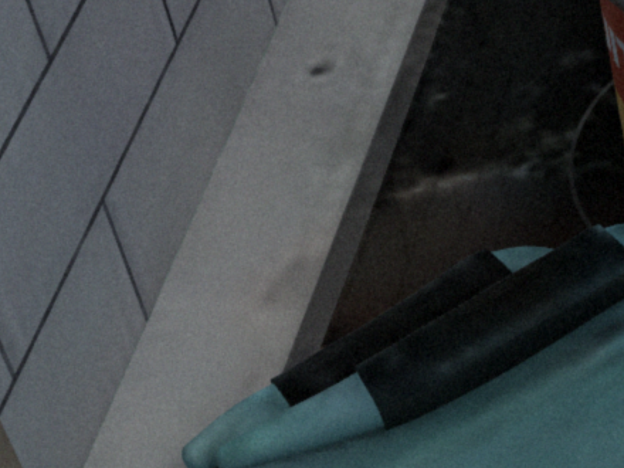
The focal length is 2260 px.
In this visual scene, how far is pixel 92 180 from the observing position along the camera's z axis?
46.0 centimetres

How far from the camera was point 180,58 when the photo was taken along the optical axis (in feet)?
1.638

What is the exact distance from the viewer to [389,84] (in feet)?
1.736

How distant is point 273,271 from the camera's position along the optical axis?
0.492m

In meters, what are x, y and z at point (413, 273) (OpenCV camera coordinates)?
(0.021, 0.008, 0.476)

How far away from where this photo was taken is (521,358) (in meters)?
0.413

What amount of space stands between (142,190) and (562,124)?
0.310 feet

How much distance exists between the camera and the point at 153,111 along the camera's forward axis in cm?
48.7

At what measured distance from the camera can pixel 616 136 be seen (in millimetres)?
494

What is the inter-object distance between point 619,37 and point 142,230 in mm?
111

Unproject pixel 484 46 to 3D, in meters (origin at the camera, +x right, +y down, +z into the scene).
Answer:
(0.040, -0.044, 0.525)

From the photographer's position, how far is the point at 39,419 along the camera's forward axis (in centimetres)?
44.2

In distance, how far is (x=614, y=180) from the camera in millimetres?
484

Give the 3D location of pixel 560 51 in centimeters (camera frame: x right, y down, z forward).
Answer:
(5.7, -4.2, 51.8)

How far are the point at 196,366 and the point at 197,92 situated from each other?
0.224 feet
